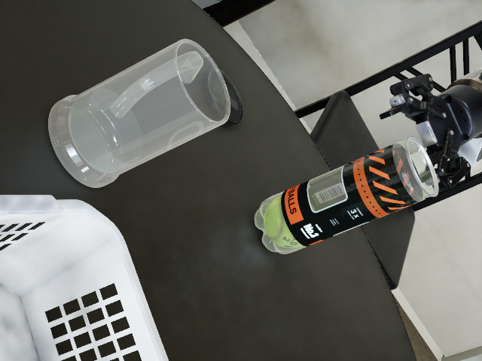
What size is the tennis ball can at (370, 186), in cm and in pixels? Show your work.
Real span ≈ 21.7 cm
Opposite edges: (262, 231), (431, 162)
Span in pixels = √((431 - 262)² + (231 - 162)²) = 183 px
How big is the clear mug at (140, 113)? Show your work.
Real span ≈ 17.2 cm
Opposite edges: (57, 155), (221, 73)
Span in pixels = √((221 - 57)² + (155 - 73)²) = 183 px
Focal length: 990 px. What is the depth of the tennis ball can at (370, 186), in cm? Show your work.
Distance from the camera = focal length × real span / span in pixels = 990 × 21.7 / 183 = 117.4 cm
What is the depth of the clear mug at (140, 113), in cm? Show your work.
Distance from the camera = focal length × real span / span in pixels = 990 × 17.2 / 183 = 93.0 cm
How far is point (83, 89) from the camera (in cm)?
100.4
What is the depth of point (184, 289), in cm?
102.3
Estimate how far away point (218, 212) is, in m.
1.15
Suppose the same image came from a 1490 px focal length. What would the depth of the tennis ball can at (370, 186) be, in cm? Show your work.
Distance from the camera = focal length × real span / span in pixels = 1490 × 21.7 / 183 = 176.7 cm
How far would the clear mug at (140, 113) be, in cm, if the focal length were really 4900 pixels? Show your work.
Distance from the camera = focal length × real span / span in pixels = 4900 × 17.2 / 183 = 460.5 cm
